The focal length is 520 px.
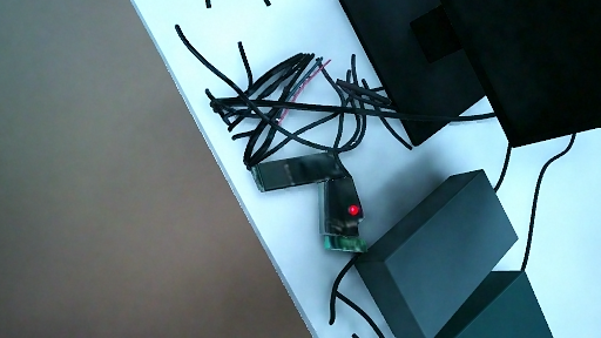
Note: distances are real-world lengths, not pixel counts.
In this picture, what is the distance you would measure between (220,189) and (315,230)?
11.6 centimetres

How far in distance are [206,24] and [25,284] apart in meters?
0.29

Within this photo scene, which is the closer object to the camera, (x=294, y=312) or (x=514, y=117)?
(x=294, y=312)

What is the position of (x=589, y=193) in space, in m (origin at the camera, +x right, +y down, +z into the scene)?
(0.473, 0.039, 0.844)

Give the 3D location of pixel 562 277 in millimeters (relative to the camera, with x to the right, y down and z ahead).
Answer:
(389, 161, 765)

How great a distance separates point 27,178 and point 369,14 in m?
0.42

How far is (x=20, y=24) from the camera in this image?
1.402ft

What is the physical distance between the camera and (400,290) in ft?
1.73

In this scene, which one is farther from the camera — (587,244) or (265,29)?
(587,244)

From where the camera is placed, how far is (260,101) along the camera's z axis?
0.51 metres

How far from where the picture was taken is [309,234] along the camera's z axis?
1.785ft

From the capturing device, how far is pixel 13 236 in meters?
0.40

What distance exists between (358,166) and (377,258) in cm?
11.4

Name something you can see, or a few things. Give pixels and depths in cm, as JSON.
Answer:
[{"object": "adapter", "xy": [325, 170], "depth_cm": 55.3}]

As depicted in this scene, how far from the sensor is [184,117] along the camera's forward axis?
0.49 meters

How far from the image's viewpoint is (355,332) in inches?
21.77

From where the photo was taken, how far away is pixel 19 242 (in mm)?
399

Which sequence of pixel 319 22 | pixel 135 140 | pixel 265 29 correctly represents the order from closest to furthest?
pixel 135 140 < pixel 265 29 < pixel 319 22
